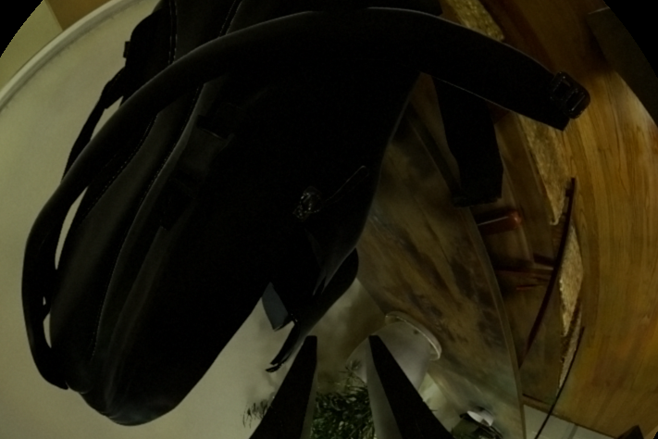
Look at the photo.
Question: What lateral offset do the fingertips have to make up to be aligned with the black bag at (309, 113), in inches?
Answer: Left by 0.5 in

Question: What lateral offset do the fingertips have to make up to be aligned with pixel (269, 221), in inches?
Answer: Left by 1.1 in

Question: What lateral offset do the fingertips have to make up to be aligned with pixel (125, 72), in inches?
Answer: Left by 9.0 in

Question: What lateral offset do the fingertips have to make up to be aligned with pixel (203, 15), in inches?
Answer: Left by 4.2 in

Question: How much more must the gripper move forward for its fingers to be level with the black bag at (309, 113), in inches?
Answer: 2.3 in

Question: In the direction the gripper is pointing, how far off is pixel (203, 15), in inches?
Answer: 6.5 in

